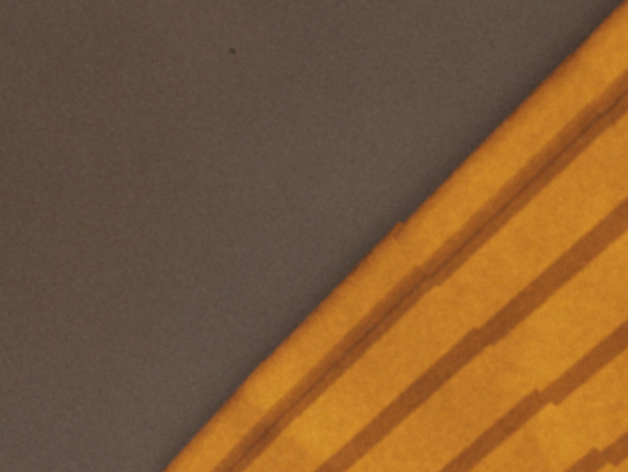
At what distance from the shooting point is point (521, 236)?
21.4cm

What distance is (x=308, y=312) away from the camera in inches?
10.12

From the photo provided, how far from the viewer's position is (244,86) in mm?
253

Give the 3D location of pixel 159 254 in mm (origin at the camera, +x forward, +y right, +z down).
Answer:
(281, -57, 7)

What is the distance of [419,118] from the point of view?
22.7 cm

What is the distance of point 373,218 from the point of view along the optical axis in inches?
9.44

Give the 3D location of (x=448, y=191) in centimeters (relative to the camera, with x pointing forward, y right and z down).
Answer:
(22.2, 4.4, -1.4)

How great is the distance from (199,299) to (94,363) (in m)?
0.06

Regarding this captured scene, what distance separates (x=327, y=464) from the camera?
25.9 centimetres

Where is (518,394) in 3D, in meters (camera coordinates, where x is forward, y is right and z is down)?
(0.222, 0.067, 0.051)

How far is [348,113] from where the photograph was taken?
238 millimetres

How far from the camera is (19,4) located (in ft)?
0.95

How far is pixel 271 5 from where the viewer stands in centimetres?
24.3
